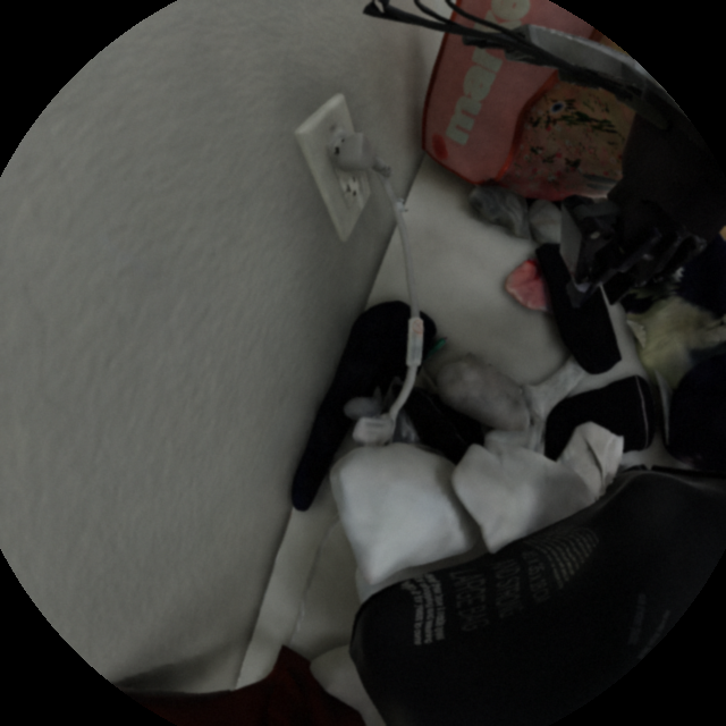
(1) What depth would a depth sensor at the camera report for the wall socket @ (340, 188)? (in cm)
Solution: 19 centimeters
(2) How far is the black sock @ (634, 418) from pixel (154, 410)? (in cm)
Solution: 41 centimeters
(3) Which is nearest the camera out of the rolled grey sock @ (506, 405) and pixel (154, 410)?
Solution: pixel (154, 410)
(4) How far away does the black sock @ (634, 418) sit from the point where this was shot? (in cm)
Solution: 20 centimeters
